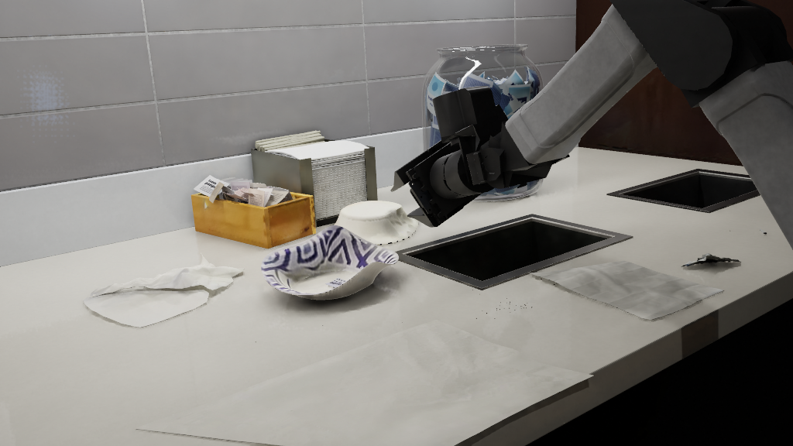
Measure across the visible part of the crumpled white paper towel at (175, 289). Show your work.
Real size: about 17.4 cm
Edge pixels: (100, 315), (236, 268)
Size in pixels = sqrt((236 - 100)^2 + (315 - 268)^2) = 144 px
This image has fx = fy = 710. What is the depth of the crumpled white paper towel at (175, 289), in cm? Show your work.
Depth = focal length * real size / size in pixels = 710 * 17.4 / 144 = 85.8 cm
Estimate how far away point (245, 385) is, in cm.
61.2
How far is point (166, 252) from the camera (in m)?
1.016
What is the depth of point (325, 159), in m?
1.093
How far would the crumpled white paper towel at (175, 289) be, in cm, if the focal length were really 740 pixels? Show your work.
Depth = focal length * real size / size in pixels = 740 * 17.4 / 144 = 89.4 cm
